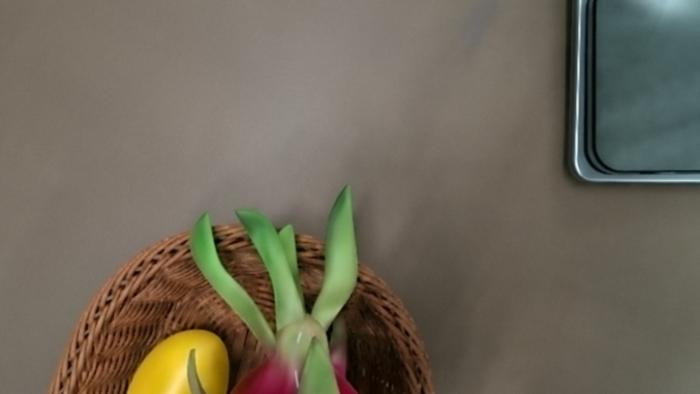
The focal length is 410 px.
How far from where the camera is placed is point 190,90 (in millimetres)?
322

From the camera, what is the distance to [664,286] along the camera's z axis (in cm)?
35.0

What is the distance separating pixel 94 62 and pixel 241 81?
115 mm

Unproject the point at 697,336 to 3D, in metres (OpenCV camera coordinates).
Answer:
(0.279, 0.117, 0.349)

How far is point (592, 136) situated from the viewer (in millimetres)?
320

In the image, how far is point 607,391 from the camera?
0.337 meters

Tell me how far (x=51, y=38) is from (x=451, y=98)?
12.43 inches

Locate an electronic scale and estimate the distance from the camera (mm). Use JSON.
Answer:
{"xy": [645, 58], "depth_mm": 328}

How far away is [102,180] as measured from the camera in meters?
0.308

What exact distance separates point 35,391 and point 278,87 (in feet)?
1.017

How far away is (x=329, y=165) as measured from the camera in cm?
32.9

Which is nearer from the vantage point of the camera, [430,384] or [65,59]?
[430,384]

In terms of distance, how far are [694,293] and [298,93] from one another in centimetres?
35.8

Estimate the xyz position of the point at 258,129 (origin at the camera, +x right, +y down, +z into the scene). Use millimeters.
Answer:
(-75, -50, 325)

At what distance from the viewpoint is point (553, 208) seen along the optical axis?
345 mm

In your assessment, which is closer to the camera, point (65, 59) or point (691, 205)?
point (65, 59)

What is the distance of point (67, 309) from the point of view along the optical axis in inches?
11.63

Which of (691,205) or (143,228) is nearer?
(143,228)
